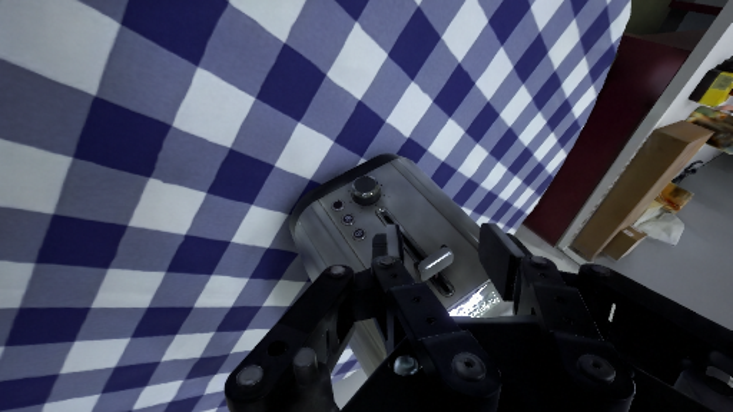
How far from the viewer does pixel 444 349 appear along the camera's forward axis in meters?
0.069

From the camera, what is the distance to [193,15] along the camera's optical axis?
0.181 m

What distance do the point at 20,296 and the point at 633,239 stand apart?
4.369 feet

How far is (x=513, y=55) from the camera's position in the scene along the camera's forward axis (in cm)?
34.6

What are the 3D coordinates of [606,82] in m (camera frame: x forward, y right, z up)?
(0.868, 0.668, 0.345)

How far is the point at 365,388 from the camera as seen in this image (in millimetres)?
71

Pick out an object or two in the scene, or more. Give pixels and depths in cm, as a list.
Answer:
- long carton (680, 138): 78.6 cm
- small carton (630, 241): 99.1 cm

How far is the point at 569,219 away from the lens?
1.069 m

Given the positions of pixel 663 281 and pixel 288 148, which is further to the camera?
pixel 663 281

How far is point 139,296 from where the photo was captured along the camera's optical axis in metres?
0.275

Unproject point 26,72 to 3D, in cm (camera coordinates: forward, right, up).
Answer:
(15.9, -17.3, 6.8)

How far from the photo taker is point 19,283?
0.217 metres

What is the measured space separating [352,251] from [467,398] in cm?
19.5

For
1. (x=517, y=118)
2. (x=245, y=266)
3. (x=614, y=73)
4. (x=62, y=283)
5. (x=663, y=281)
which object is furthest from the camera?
(x=663, y=281)

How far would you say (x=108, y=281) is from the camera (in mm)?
250

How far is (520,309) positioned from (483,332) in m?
0.034

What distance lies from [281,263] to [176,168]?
16.0 cm

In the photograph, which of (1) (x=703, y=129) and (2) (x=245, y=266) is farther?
(1) (x=703, y=129)
